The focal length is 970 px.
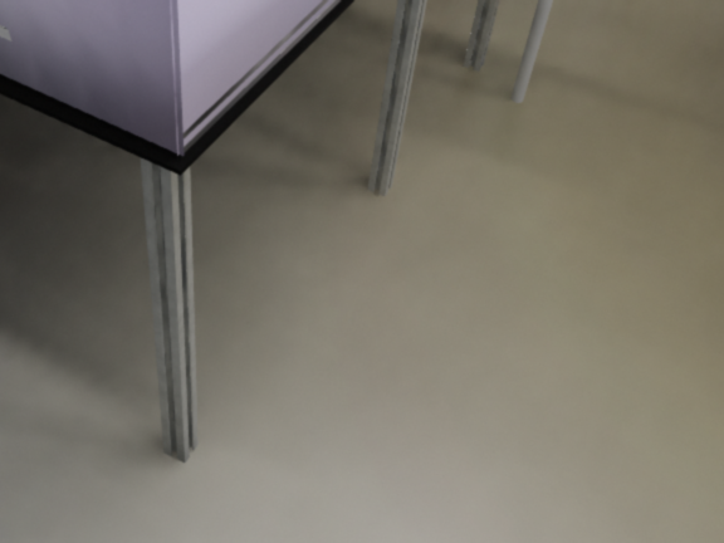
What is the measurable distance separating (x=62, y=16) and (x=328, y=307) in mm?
912

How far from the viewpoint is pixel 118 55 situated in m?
0.912

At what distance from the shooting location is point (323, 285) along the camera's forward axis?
1.775 meters

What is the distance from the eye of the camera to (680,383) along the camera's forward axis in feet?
5.635

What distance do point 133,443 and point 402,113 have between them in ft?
2.546

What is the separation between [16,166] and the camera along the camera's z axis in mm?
1889

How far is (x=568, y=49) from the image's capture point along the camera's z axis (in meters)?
2.364

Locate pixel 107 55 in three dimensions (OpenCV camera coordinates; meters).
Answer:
(-0.242, -0.205, 0.920)

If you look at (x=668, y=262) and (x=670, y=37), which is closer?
(x=668, y=262)

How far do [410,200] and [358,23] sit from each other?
60.9cm

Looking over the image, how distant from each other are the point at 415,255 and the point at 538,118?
21.12 inches

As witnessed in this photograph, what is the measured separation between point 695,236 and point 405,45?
0.746 metres

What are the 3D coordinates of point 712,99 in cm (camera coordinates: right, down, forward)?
(83.1, -40.7, 229.3)

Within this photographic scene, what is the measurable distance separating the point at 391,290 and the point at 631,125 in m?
0.784

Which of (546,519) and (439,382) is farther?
(439,382)

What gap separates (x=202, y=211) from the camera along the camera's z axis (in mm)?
1865

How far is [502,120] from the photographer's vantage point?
2.154m

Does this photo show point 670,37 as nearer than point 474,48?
No

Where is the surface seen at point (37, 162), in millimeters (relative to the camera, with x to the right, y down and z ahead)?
(-640, -214, 1903)

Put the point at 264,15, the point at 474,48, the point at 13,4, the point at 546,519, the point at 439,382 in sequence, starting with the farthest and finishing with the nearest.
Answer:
1. the point at 474,48
2. the point at 439,382
3. the point at 546,519
4. the point at 264,15
5. the point at 13,4

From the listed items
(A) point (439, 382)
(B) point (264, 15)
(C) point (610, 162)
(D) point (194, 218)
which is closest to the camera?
(B) point (264, 15)

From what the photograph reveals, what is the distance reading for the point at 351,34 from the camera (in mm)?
2305

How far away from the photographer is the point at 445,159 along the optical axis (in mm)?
2046
